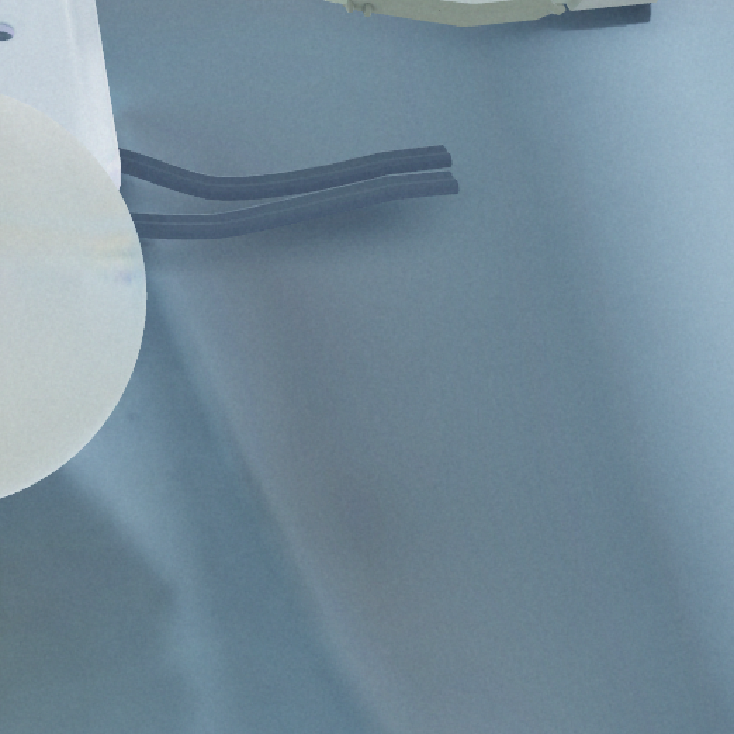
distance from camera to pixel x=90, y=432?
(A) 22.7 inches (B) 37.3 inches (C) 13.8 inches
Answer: A
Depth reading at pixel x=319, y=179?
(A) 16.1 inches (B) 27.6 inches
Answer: B
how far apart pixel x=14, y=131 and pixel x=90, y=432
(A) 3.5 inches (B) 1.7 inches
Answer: B
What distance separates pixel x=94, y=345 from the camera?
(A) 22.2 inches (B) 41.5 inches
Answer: A
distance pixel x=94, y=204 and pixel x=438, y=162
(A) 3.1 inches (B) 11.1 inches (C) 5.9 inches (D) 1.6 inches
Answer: C
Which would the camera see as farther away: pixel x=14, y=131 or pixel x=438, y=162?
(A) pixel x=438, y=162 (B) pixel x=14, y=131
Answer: A
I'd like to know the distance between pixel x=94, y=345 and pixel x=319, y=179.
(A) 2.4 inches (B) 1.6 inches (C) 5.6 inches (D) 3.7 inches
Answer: C
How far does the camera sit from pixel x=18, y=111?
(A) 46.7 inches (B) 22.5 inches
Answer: B
